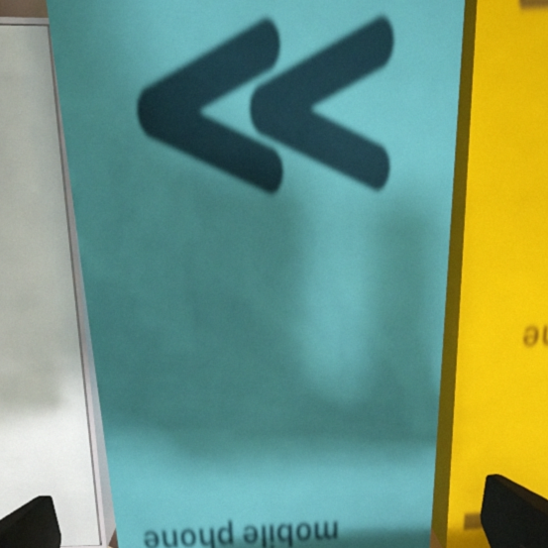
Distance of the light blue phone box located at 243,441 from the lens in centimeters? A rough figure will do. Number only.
12
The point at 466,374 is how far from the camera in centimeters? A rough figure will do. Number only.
11
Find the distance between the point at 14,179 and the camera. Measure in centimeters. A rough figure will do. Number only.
12
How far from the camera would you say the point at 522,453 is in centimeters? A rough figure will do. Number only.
12
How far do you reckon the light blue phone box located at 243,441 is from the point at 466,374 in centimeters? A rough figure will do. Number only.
6
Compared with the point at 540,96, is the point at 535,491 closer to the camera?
No.
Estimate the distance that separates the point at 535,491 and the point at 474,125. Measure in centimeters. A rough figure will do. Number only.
10
